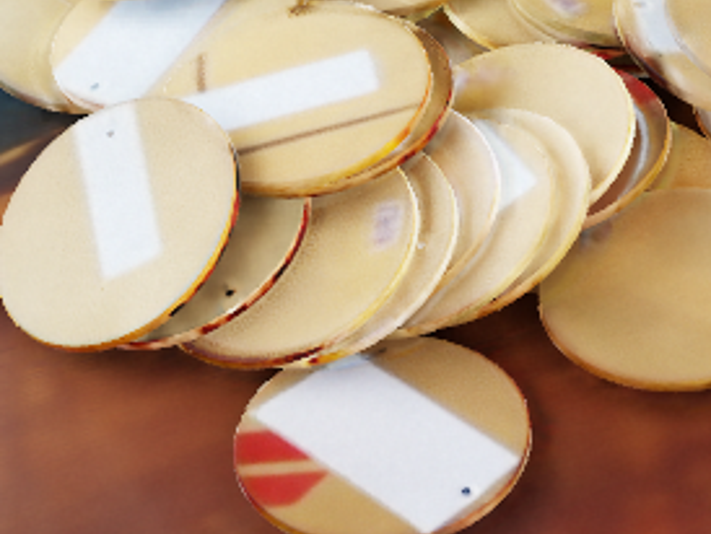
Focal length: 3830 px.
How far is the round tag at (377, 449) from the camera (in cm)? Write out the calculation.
Real size ≈ 5.1 cm
Opposite edges: (241, 490), (526, 405)
Size in the image = √((526 − 241)² + (490 − 405)²) = 297 px
Distance = focal length × real size ÷ size in the image = 3830 × 5.1 ÷ 297 = 65.8 cm
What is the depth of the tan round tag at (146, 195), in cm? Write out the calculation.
Real size ≈ 5.1 cm
Opposite edges: (18, 325), (218, 124)
Size in the image = √((218 − 18)² + (325 − 124)²) = 284 px
Distance = focal length × real size ÷ size in the image = 3830 × 5.1 ÷ 284 = 68.8 cm
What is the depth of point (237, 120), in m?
0.698
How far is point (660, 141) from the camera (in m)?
0.711
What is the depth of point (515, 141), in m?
0.699
